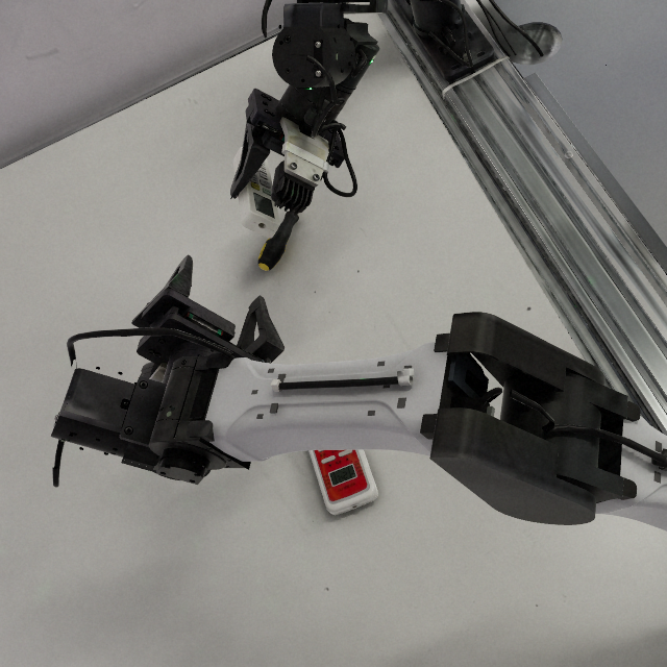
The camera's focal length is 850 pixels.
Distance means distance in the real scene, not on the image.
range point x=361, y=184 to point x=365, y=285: 15 cm
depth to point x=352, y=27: 79 cm
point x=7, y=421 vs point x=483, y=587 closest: point x=483, y=587
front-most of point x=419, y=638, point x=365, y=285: point x=419, y=638
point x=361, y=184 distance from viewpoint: 106 cm
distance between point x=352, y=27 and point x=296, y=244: 32 cm
